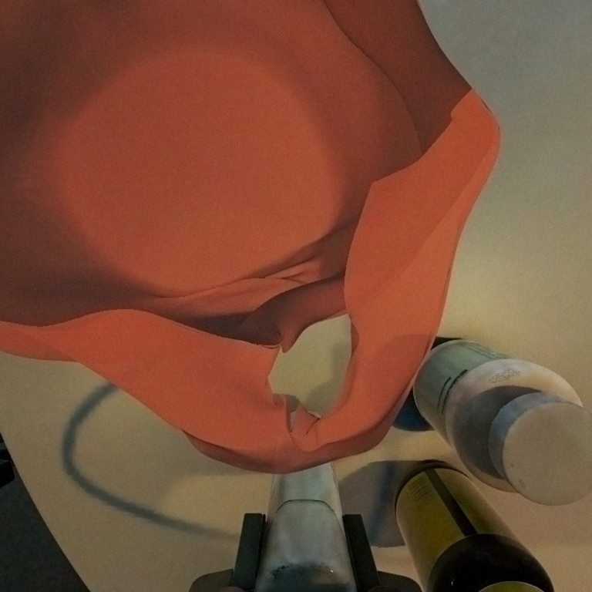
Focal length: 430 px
Find the distance between the point at (452, 53) and the camera. Answer in a sentence.
=> It's about 0.239 m away.
Let me know the depth of the point at (131, 434). Answer in a sentence.
=> It's roughly 0.253 m from the lens.
Is the point at (310, 499) nearer the camera than the point at (63, 449), or is it the reverse? Answer in a sentence.
=> The point at (310, 499) is the nearer one.
Find the depth of the point at (424, 521). Tell me briefly.
=> Approximately 0.204 m.
Find the depth of the point at (513, 331). Tell me briefly.
=> 0.246 m from the camera.
Give me the depth of the point at (399, 557). Tell me briefly.
=> About 0.254 m.
